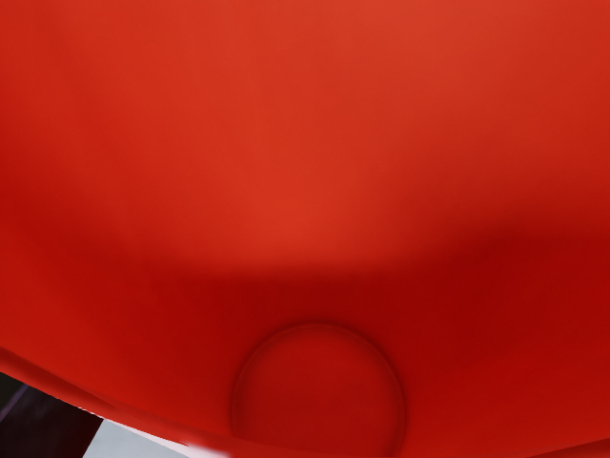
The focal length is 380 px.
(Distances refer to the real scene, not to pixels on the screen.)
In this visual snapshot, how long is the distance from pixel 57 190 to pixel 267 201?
2.22 inches

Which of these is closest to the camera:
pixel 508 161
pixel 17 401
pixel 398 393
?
pixel 17 401

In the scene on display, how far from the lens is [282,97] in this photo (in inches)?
3.37

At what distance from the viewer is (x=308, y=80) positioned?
8.4cm

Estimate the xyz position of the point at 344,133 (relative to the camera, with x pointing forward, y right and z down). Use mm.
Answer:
(92, 10, -23)

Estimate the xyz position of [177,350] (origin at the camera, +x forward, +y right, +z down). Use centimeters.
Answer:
(8.6, -2.9, 2.8)

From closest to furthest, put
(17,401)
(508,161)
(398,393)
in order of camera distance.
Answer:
(17,401) < (508,161) < (398,393)

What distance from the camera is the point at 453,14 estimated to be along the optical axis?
0.227ft

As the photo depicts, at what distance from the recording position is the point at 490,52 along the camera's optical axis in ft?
0.225

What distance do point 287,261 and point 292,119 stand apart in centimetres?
4.9

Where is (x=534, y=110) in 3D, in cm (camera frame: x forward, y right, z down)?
(6.6, 4.0, -2.0)

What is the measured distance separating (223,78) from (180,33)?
1.2 cm

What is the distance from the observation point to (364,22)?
2.98 inches

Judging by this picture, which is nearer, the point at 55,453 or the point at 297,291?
the point at 55,453

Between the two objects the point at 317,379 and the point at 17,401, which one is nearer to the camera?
the point at 17,401

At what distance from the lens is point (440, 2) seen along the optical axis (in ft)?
0.227

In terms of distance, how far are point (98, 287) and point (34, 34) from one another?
35 mm

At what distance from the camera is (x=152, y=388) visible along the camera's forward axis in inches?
2.36

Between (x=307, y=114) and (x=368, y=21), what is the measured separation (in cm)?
2.3

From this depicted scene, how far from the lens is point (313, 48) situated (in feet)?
0.261

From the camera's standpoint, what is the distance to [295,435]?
12.2cm

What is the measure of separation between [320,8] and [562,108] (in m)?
0.047

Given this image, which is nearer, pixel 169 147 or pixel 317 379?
pixel 169 147
